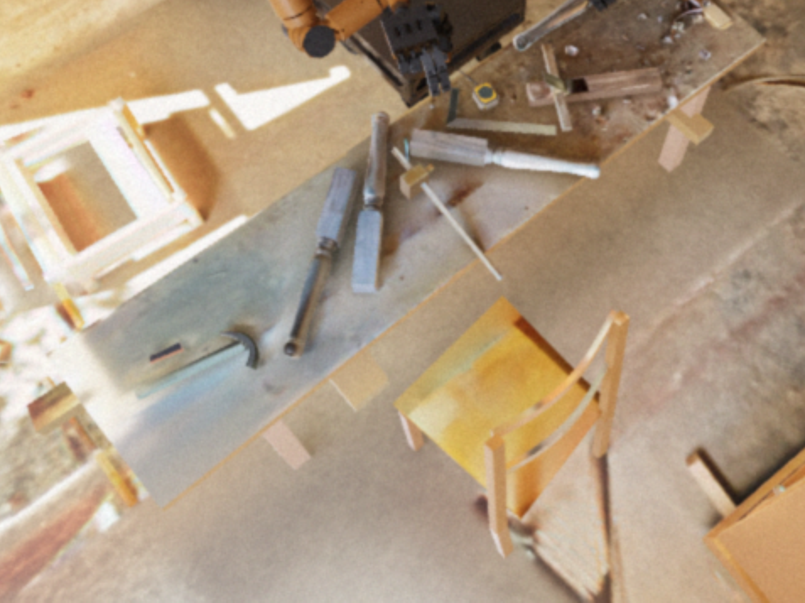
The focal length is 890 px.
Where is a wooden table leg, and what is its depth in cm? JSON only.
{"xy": [324, 235], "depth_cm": 225.8}
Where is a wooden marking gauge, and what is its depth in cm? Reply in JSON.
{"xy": [407, 183], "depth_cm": 228.3}
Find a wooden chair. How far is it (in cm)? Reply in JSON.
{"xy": [497, 372], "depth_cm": 240.1}
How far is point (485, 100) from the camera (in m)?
2.479
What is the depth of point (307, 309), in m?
2.178
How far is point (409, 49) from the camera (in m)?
2.278
